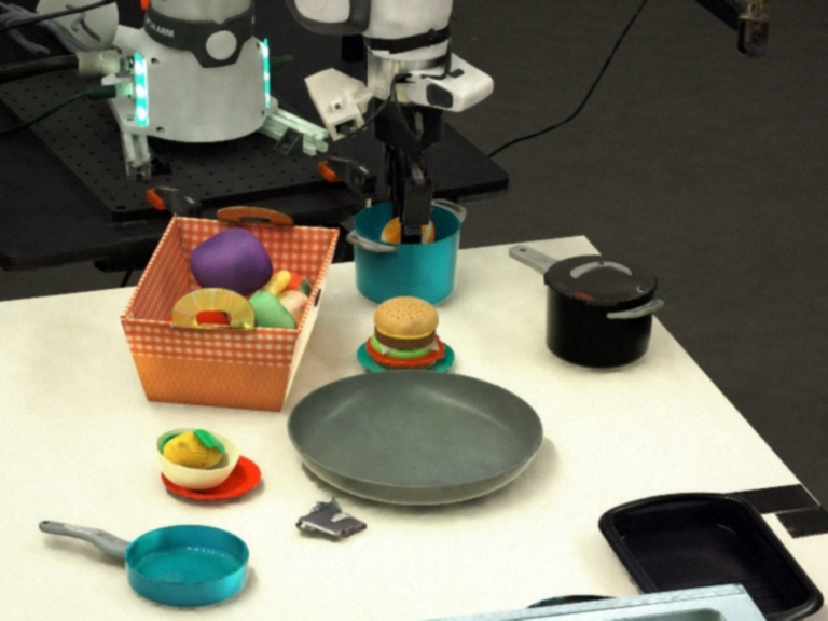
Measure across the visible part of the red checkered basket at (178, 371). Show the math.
Actual size ~ 18.1 cm
Edge pixels: (137, 286), (310, 333)
Size in pixels = sqrt((310 - 137)**2 + (333 - 286)**2) = 179 px
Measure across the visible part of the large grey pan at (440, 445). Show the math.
Actual size ~ 24.7 cm
Edge pixels: (289, 437), (542, 437)
Size in pixels = 542 - 289 = 253 px
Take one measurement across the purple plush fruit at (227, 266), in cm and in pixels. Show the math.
Actual size ~ 7.7 cm
Edge pixels: (197, 282), (265, 248)
Size in pixels = sqrt((265 - 197)**2 + (282 - 248)**2) = 76 px
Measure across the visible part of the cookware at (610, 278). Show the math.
Actual size ~ 11.2 cm
Edge pixels: (546, 273), (655, 283)
Size in pixels = sqrt((655 - 546)**2 + (283 - 273)**2) = 109 px
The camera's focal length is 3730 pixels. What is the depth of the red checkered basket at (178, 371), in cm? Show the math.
Depth = focal length * actual size / size in pixels = 3730 * 18.1 / 179 = 377.2 cm
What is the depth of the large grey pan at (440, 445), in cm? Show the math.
Depth = focal length * actual size / size in pixels = 3730 * 24.7 / 253 = 364.2 cm
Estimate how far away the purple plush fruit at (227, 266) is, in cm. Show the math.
Depth = focal length * actual size / size in pixels = 3730 * 7.7 / 76 = 377.9 cm
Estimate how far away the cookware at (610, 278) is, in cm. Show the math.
Depth = focal length * actual size / size in pixels = 3730 * 11.2 / 109 = 383.3 cm
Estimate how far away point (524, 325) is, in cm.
392.9
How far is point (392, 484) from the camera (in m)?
3.518
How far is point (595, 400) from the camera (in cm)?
377.4
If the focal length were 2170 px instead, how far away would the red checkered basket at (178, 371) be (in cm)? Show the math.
Depth = focal length * actual size / size in pixels = 2170 * 18.1 / 179 = 219.4 cm
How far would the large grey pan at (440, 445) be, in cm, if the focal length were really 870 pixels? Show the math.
Depth = focal length * actual size / size in pixels = 870 * 24.7 / 253 = 84.9 cm
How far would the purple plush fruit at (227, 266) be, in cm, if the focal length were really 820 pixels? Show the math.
Depth = focal length * actual size / size in pixels = 820 * 7.7 / 76 = 83.1 cm
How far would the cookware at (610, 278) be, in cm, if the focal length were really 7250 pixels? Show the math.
Depth = focal length * actual size / size in pixels = 7250 * 11.2 / 109 = 745.0 cm
